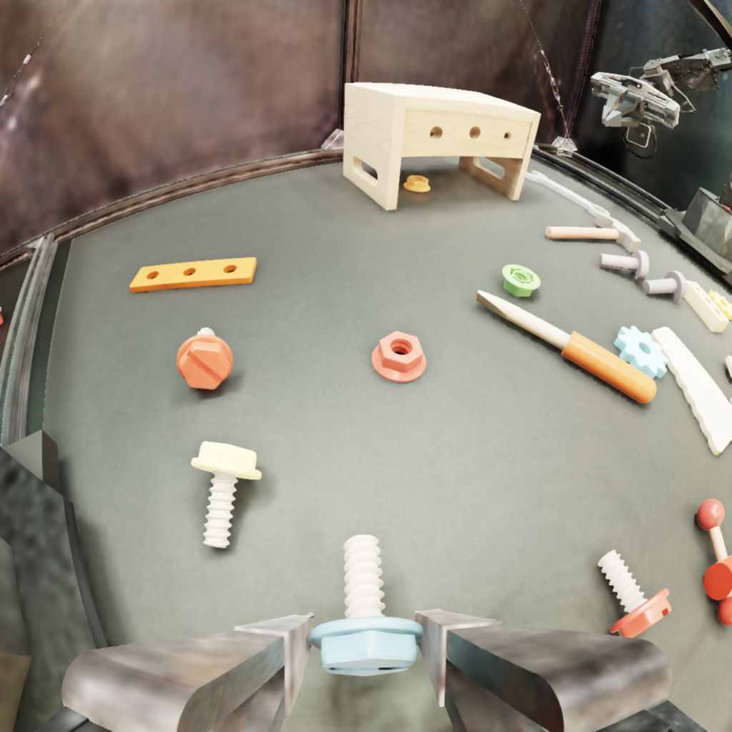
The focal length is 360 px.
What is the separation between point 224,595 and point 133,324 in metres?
0.204

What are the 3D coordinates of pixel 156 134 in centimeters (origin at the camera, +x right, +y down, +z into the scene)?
(-25.5, -28.2, 33.1)

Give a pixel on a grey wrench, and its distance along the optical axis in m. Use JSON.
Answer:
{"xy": [548, 184], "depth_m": 0.490}

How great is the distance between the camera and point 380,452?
184 millimetres

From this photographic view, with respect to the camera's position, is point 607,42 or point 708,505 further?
point 607,42

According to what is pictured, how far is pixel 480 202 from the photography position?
0.407 metres

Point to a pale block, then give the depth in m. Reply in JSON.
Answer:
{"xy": [716, 315], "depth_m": 0.275}

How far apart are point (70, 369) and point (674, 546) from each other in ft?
1.366

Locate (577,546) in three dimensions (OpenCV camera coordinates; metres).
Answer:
(0.108, 0.093, 0.150)

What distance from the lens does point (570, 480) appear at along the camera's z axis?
0.175m

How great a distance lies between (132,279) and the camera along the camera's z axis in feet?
0.897

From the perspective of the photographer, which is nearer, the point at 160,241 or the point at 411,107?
the point at 411,107

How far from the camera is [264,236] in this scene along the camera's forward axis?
321 mm

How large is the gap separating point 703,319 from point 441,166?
1.391 ft

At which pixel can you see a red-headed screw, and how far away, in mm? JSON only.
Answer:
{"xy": [619, 579], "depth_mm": 124}

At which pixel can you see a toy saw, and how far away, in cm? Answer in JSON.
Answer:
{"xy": [693, 387], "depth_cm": 21.6}

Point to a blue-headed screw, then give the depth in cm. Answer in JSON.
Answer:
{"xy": [376, 635], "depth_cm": 7.6}

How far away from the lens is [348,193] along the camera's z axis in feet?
1.296

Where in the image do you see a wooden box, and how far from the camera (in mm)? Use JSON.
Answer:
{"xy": [497, 135], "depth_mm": 342}

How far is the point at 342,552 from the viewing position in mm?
149

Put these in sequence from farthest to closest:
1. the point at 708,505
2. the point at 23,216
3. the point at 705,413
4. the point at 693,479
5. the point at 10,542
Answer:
the point at 23,216 → the point at 705,413 → the point at 693,479 → the point at 708,505 → the point at 10,542

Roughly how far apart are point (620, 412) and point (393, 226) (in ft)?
0.865

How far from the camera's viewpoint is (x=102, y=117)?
274 millimetres
